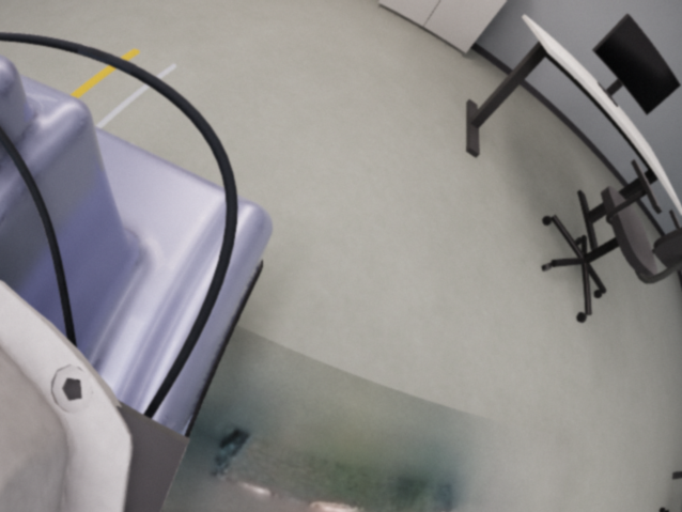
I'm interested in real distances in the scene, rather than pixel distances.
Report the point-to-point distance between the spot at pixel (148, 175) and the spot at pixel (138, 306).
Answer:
About 24.3 centimetres.
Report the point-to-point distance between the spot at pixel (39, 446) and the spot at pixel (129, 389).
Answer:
About 40.0 centimetres.
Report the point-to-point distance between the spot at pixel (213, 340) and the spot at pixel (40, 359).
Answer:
About 40.8 centimetres.
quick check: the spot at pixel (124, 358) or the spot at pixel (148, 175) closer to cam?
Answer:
The spot at pixel (124, 358).
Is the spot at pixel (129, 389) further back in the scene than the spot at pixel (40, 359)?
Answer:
Yes.
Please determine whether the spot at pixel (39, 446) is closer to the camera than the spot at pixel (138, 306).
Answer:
Yes.
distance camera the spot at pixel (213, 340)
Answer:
About 46.6 centimetres.
